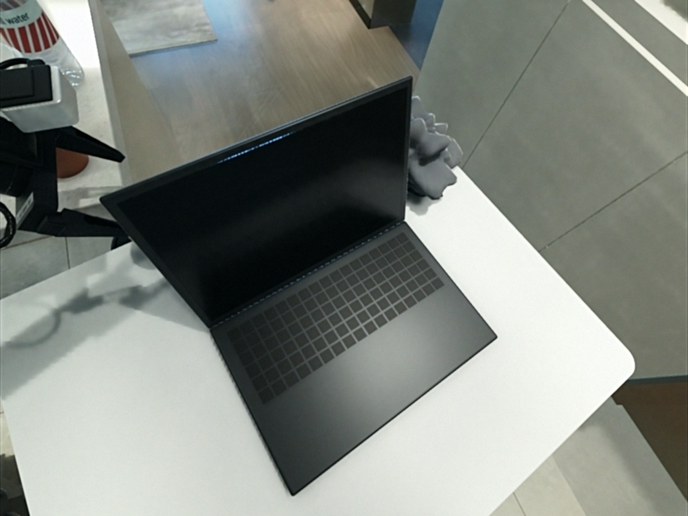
What's the range from the camera to the laptop at (368, 349) (inches)?
Answer: 18.5 inches
What's the range from the camera to the spot at pixel (9, 340) (inches)?
Answer: 17.8 inches
What's the range from the camera to the spot at pixel (123, 502) (inches)?
Answer: 15.4 inches
What's the range from the camera to the spot at pixel (623, 353) (inches)?
Answer: 20.6 inches
What's the range from the camera to the spot at pixel (473, 61) (inches)?
Answer: 38.3 inches
What's the range from the camera to the spot at pixel (506, 424) (inches)?
Answer: 18.3 inches
depth of the spot at pixel (1, 119)
Report lengths in inches.
Answer: 10.9 inches
distance camera the spot at pixel (441, 349)
Report lengths in inches.
Answer: 18.9 inches
